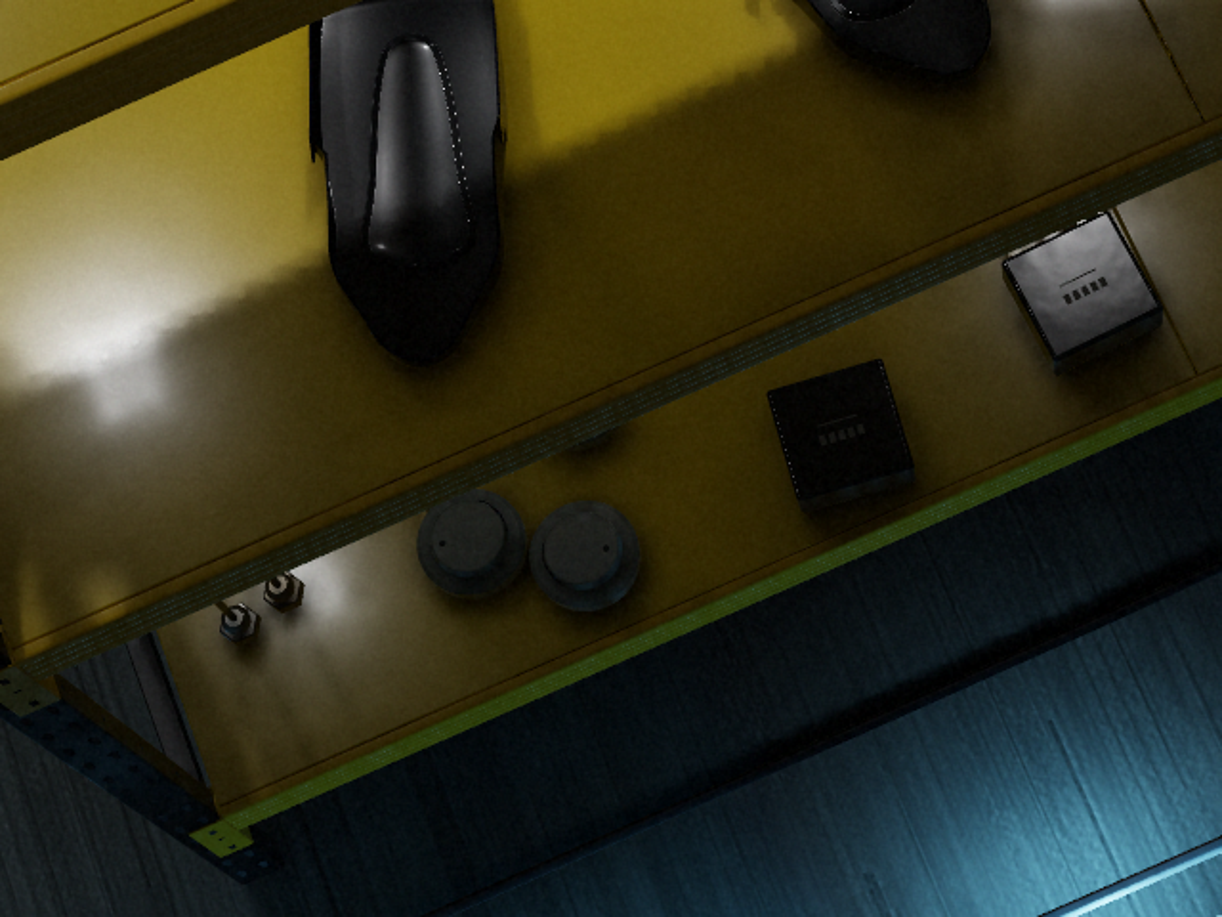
the small black box near (1049, 285) real width - 0.1 metres
farther from lens, the black plastic housing near (440, 174) or the bolt near (241, 627) - the bolt
